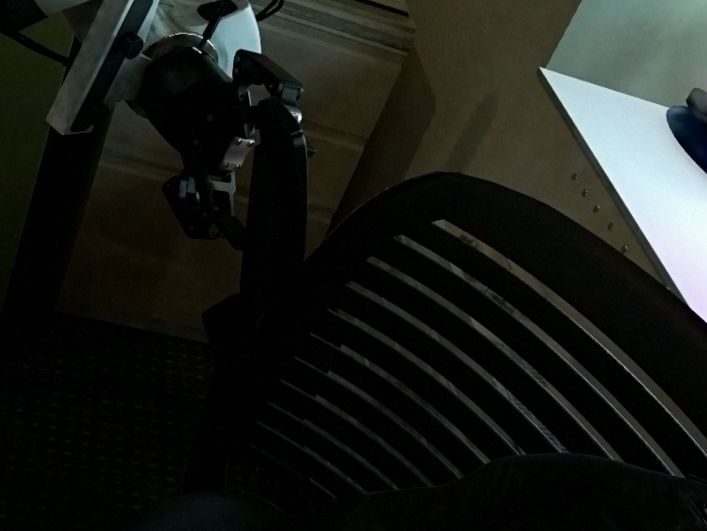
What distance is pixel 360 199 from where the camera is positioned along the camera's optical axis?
192.6 centimetres

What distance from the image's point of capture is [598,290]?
2.485ft

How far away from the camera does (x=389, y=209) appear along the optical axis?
2.609 ft

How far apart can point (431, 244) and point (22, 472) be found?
93.2 cm

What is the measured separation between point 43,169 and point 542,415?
5.117 feet

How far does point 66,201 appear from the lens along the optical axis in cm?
205.0

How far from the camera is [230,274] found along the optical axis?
1769mm

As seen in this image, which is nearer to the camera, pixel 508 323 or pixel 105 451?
pixel 508 323

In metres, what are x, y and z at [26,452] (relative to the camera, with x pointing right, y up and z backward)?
(-0.471, -0.270, -1.531)

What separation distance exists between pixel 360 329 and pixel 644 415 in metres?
0.224

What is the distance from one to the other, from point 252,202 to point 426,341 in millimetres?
169

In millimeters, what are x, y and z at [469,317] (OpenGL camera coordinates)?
(126, -57, -1156)

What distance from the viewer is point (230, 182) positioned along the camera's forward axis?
85.7 cm

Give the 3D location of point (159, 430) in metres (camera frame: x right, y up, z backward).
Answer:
(-0.304, -0.258, -1.668)

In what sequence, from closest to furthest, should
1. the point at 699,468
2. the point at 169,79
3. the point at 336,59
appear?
1. the point at 699,468
2. the point at 169,79
3. the point at 336,59

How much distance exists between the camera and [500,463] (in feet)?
2.346

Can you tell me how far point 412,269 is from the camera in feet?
2.630

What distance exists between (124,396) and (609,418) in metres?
1.105

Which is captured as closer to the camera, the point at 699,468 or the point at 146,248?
the point at 699,468

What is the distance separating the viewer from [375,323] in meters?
0.821

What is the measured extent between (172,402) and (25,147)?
1.687ft

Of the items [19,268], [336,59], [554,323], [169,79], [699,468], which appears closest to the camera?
[699,468]

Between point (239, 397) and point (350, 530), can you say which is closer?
point (350, 530)
